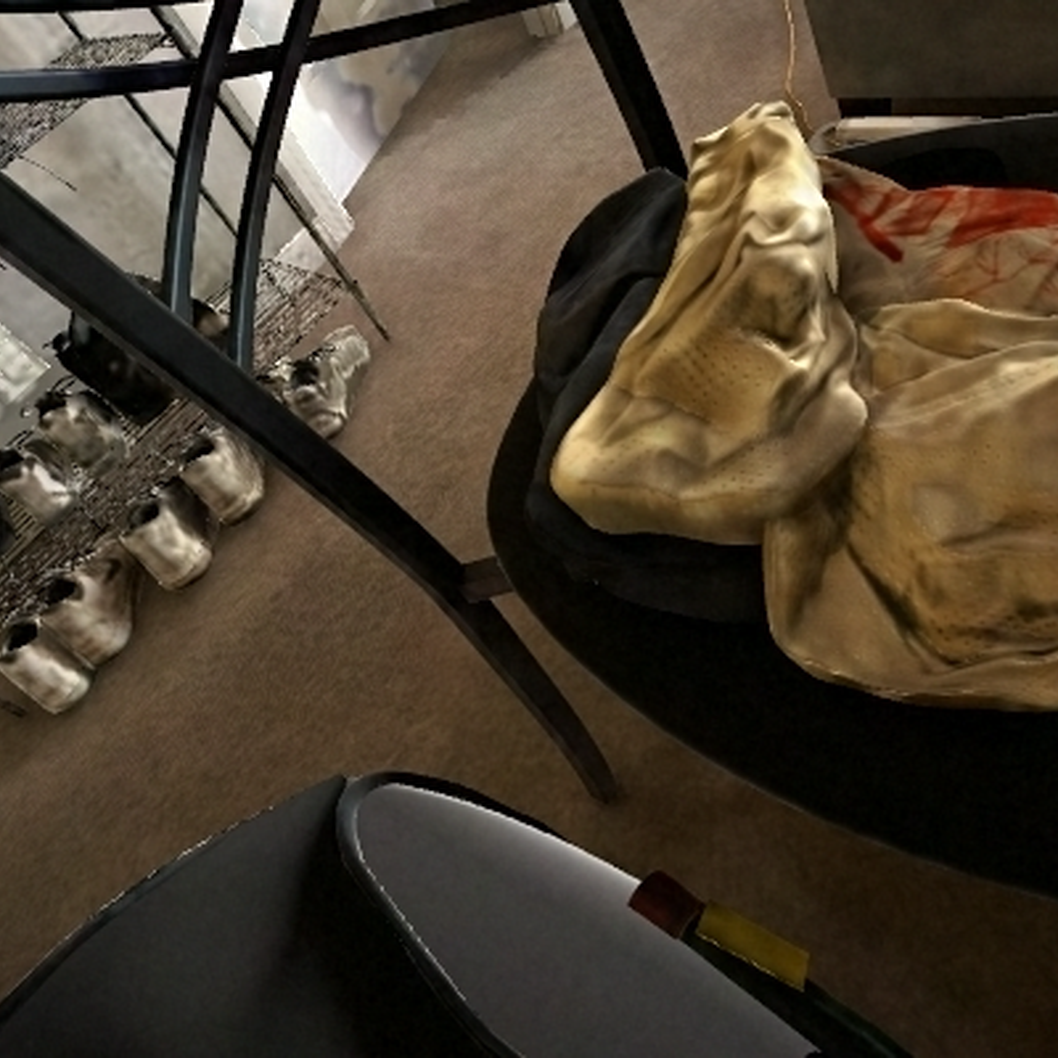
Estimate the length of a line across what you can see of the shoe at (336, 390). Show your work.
Physical size ≈ 13.1 cm
Endpoints: (311, 352), (351, 412)
Apparent size = √((351 - 311)² + (412 - 352)²) = 72 px
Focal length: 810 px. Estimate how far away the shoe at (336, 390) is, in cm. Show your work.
Distance from the camera = focal length · physical size / apparent size = 810 · 13.1 / 72 = 147.4 cm
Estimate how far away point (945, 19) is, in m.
1.04
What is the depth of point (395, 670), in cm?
109.0
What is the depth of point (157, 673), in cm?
127.4
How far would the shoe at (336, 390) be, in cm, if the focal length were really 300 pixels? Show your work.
Distance from the camera = focal length · physical size / apparent size = 300 · 13.1 / 72 = 54.6 cm
